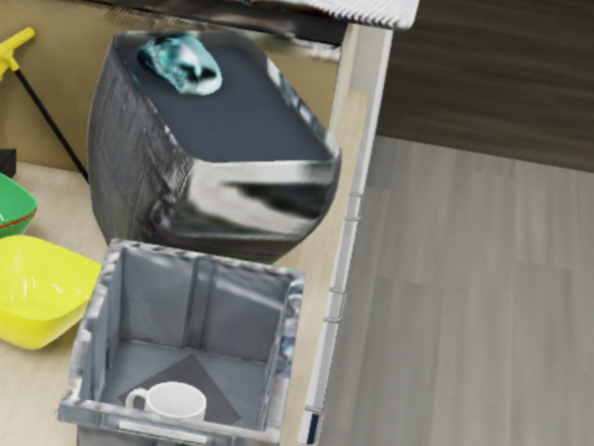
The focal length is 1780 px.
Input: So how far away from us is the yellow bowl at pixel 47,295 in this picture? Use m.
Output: The yellow bowl at pixel 47,295 sits about 2.67 m away.
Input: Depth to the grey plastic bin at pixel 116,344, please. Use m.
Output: Close to 2.57 m.
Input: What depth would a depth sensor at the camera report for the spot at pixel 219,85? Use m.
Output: The spot at pixel 219,85 sits about 2.77 m away.
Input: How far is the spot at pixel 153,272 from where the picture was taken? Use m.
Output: Somewhere near 2.54 m.
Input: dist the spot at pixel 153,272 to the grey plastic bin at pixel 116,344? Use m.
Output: It comes to 0.12 m.
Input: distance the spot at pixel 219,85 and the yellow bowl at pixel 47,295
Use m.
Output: Best guess: 0.42 m.
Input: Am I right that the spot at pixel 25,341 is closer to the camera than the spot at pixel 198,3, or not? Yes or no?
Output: yes
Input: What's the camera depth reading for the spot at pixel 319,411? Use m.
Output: 2.78 m from the camera.
